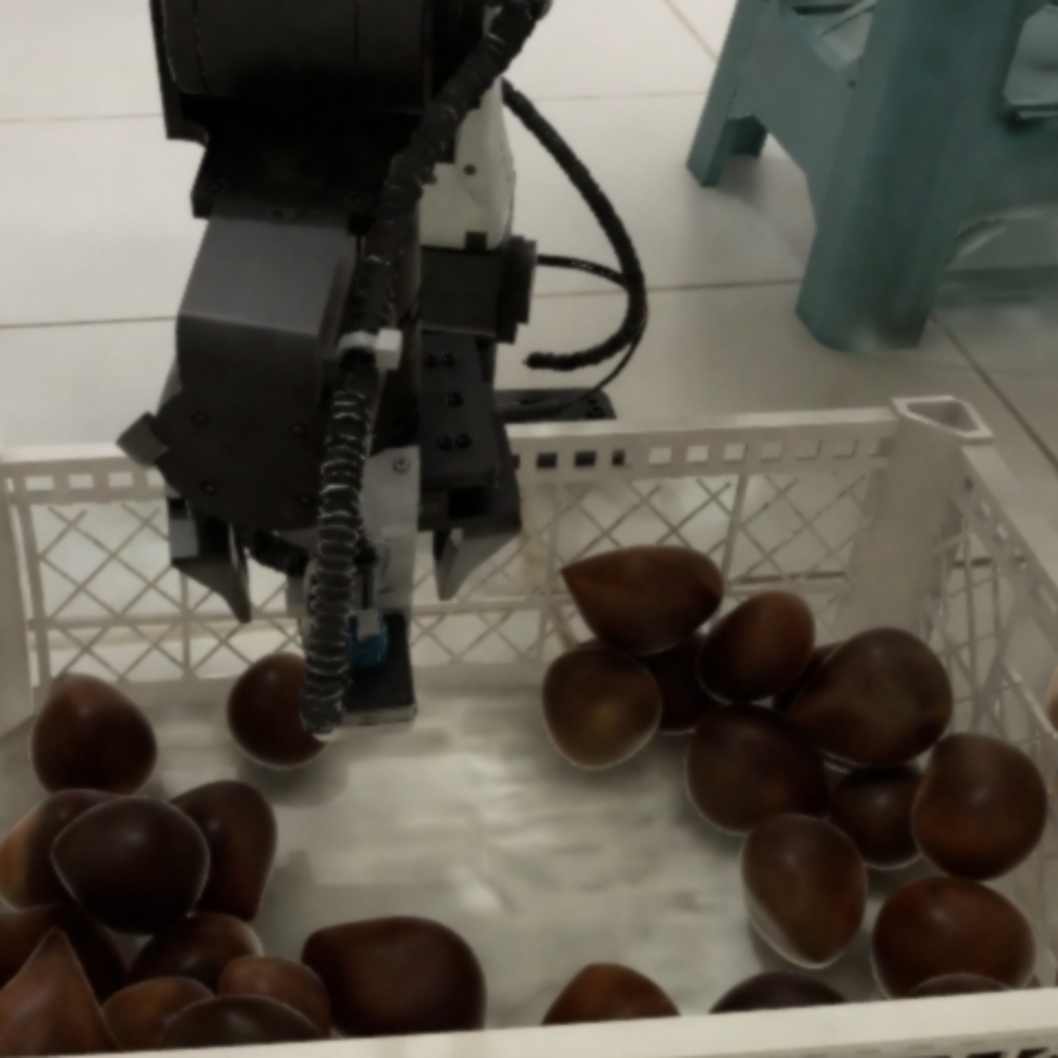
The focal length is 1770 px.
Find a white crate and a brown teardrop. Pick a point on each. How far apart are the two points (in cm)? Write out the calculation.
White crate: at (497, 875), depth: about 69.7 cm
Brown teardrop: at (976, 816), depth: about 62.9 cm
Difference in the image plane: about 16.8 cm
Depth difference = 69.7 - 62.9 = 6.8 cm
Straight-line distance = sqrt(difference in the image plane^2 + depth difference^2) = sqrt(16.8^2 + 6.8^2) = 18.1 cm
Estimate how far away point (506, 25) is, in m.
0.430
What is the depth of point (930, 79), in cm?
94.5
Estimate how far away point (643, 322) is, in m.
0.904
